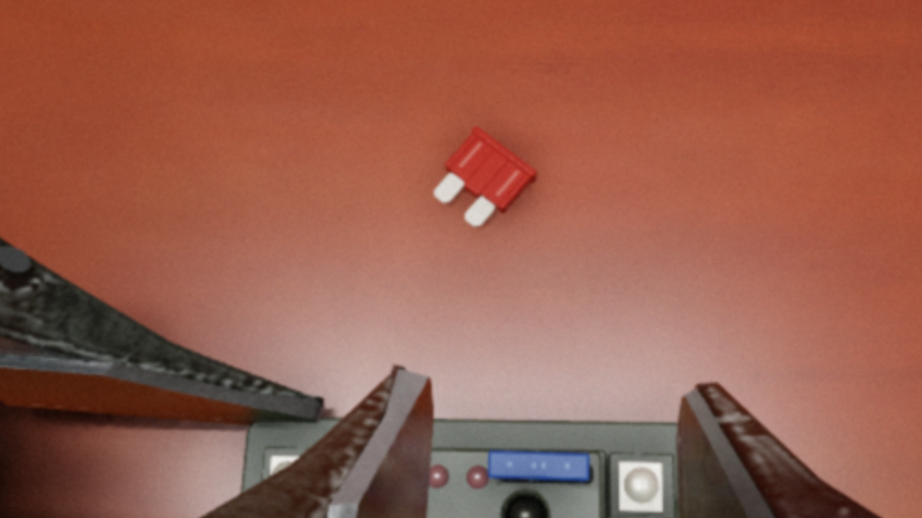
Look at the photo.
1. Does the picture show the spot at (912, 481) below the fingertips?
Yes
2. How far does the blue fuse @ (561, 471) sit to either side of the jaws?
0.3 cm right
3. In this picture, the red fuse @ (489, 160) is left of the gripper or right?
Left
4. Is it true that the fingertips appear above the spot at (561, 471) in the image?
Yes
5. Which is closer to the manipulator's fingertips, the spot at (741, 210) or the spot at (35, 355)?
The spot at (35, 355)
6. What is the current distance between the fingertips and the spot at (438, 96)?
14.8 cm
